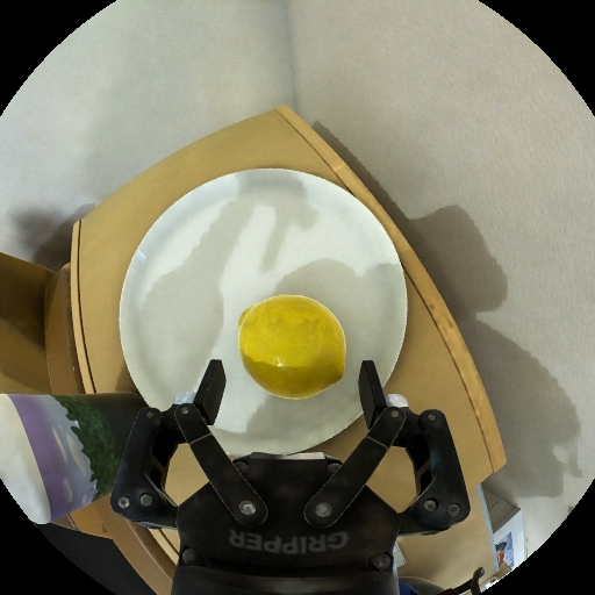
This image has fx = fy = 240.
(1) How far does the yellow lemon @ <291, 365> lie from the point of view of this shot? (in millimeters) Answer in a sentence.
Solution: The camera sees the yellow lemon @ <291, 365> at a depth of 122 mm.
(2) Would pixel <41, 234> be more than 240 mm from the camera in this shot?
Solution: yes
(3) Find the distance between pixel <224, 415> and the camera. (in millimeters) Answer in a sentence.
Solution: The distance between the camera and pixel <224, 415> comes out to 176 mm.
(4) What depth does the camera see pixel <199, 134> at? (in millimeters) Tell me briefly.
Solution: The z-distance from the camera to pixel <199, 134> is 418 mm.
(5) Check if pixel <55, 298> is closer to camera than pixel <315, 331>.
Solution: no
